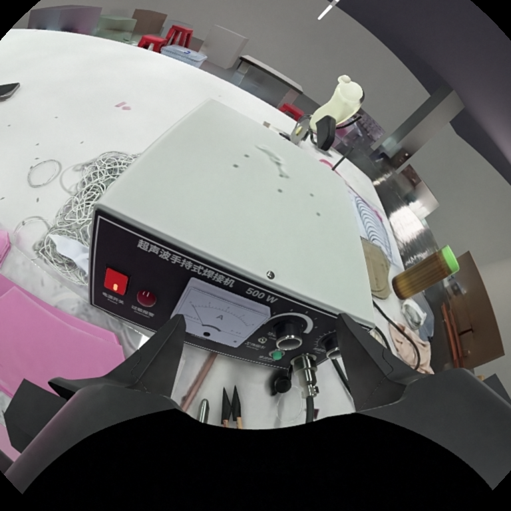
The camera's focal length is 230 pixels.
Approach-axis distance from fingertips to the thin stick, please. (Unit: cm) Format: JSON
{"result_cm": 1.9}

What is the projected distance from the fingertips to the spot at pixel (293, 311) along the approach direction? (Unit: cm) Format: JSON
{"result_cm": 4.2}

How far is the ultrasonic machine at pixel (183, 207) from where the picture was taken? (Unit: cm) Format: JSON
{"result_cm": 15.3}

Which of the spot at pixel (215, 102) and the spot at pixel (207, 191) sits nearer to my fingertips? Format: JSON
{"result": "spot at pixel (207, 191)"}

State whether the ultrasonic machine appears left or right of the gripper. Format: JSON
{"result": "left"}

The ultrasonic machine relative to the end effector axis, up/down, as seen from the wrist camera? (Unit: cm) Format: JSON Use signs: + is down.
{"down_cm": -4.8}

how far sideways is the thin stick from the tool tip
(Unit: cm) Format: JSON Use signs: + is left.
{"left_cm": 6.4}

